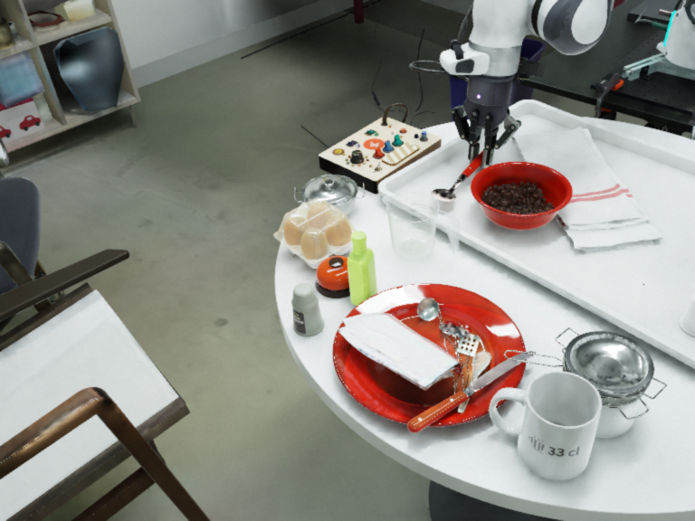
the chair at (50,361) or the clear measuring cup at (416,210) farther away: the chair
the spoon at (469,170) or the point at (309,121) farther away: the point at (309,121)
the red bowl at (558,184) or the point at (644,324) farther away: the red bowl at (558,184)
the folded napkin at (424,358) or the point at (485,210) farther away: the point at (485,210)
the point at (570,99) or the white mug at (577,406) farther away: the point at (570,99)
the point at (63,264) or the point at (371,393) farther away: the point at (63,264)
